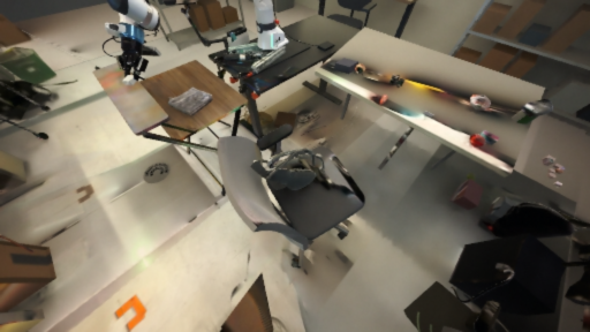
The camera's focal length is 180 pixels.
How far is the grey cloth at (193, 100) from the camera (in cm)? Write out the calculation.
Real size ≈ 19.0 cm
Endpoints: (176, 108), (209, 94)
Size in the image = sqrt((209 - 176)^2 + (108 - 94)^2) = 36 px
Depth = focal length * real size / size in the image = 180 * 19.0 / 36 = 95.0 cm
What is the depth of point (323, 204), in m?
0.957
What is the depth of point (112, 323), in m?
1.046
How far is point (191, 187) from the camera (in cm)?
152.0
